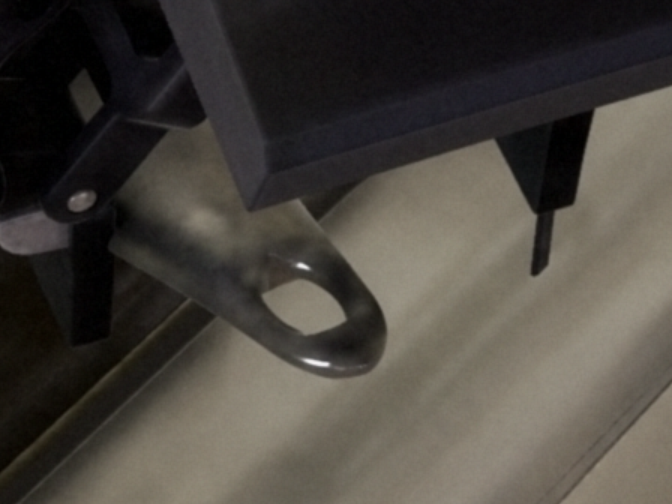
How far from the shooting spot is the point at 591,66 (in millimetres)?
532

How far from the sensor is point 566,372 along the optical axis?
86.4 cm

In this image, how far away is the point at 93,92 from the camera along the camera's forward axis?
70.2 cm

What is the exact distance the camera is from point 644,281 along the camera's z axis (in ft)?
2.893

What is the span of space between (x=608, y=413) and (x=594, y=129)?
0.255 ft

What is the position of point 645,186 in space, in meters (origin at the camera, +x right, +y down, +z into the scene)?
(0.064, -0.014, 0.900)

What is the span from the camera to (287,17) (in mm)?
522

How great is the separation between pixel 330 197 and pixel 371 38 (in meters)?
0.382

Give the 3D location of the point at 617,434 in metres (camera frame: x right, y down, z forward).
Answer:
(0.058, 0.037, 0.893)

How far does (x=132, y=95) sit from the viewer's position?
25.56 inches

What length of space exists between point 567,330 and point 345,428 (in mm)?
49

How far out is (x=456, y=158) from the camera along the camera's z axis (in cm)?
92.6

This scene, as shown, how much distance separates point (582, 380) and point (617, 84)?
1.082 feet

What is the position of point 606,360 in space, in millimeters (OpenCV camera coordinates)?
(54, 22, 872)

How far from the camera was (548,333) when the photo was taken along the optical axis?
86.7cm

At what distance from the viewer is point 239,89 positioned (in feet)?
1.709
